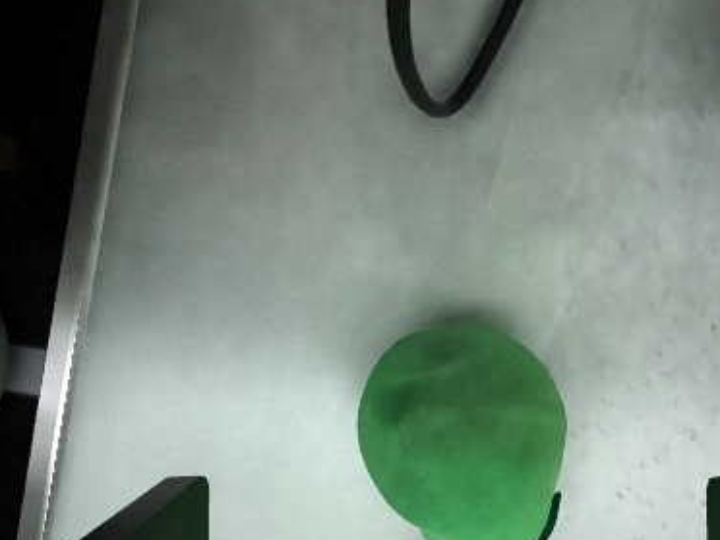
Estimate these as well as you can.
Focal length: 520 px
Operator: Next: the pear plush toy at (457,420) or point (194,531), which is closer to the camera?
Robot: point (194,531)
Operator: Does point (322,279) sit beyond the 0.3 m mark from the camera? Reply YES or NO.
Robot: NO.
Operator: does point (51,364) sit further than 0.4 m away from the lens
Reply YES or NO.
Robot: NO.
